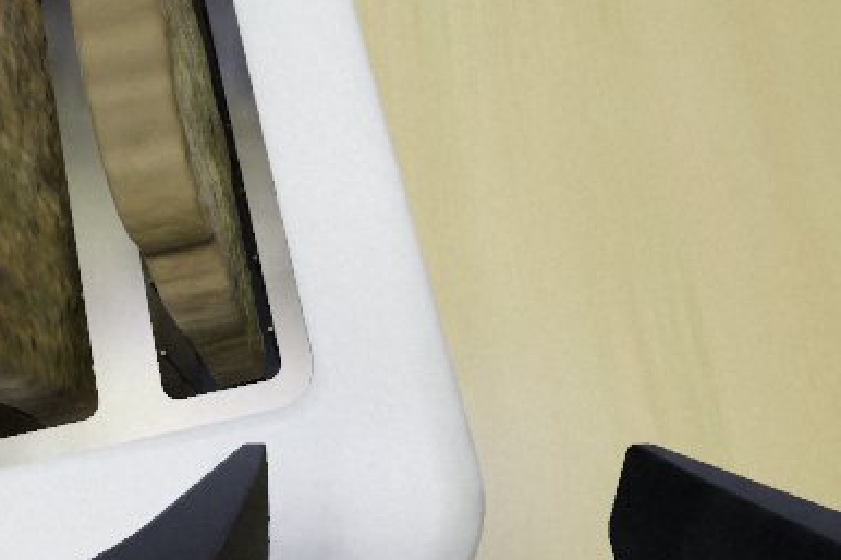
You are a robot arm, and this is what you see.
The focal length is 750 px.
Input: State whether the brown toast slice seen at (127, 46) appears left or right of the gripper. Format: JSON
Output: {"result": "left"}
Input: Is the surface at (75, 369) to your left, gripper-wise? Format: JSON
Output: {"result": true}
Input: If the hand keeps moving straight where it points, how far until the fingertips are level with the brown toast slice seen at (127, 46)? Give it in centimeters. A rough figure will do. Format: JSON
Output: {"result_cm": 5}
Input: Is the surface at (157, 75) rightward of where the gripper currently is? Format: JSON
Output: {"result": false}
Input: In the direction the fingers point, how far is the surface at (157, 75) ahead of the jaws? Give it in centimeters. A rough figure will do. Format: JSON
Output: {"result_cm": 5}
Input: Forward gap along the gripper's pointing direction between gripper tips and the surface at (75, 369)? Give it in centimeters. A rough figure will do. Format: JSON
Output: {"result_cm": 8}
